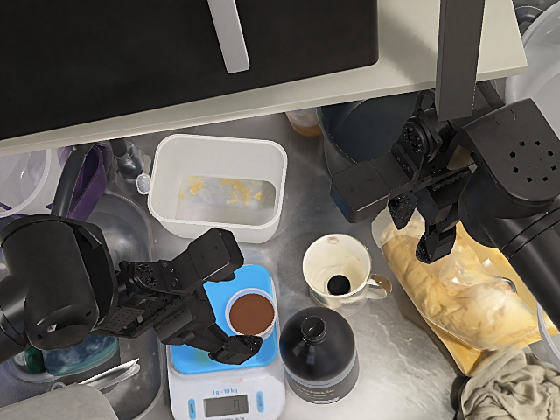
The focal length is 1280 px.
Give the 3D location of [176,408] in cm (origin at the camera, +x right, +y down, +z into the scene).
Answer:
(-13.2, 25.3, 162.7)

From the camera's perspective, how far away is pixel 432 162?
1.295 m

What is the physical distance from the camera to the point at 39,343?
1.284 meters

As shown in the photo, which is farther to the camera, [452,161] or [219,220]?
[219,220]

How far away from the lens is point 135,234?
72.22 inches

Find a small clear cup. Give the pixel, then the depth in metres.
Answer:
(244, 305), 1.614 metres

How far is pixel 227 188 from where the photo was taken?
5.761ft

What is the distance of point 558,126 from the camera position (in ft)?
5.738

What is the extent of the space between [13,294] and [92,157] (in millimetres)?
458

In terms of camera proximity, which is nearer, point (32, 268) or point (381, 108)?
point (32, 268)

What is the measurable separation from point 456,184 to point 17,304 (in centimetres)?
46.3

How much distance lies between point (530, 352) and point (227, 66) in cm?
75.2

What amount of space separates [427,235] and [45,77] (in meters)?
0.525

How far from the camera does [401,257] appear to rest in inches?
63.40

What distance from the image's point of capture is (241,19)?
990 mm

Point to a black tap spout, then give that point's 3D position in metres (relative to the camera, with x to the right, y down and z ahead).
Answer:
(78,157), at (-0.241, -0.063, 1.524)

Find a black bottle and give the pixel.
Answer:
[310, 360]

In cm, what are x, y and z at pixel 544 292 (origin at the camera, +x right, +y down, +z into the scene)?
(24.3, 7.6, 117.1)

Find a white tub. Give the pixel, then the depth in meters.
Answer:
(195,178), 1.766 meters

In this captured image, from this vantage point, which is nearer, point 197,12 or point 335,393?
point 197,12

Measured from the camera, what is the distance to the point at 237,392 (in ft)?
5.336
